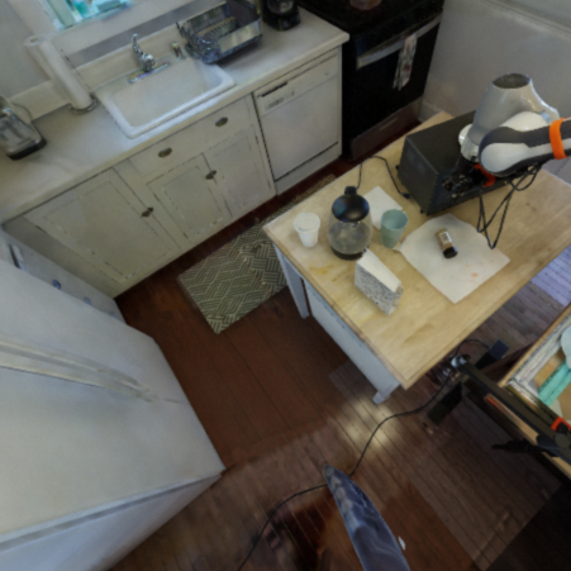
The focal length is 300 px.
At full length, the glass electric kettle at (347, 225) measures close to 0.24m.
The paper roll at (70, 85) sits 1.52m from the camera.
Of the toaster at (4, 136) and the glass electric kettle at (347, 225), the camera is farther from the toaster.
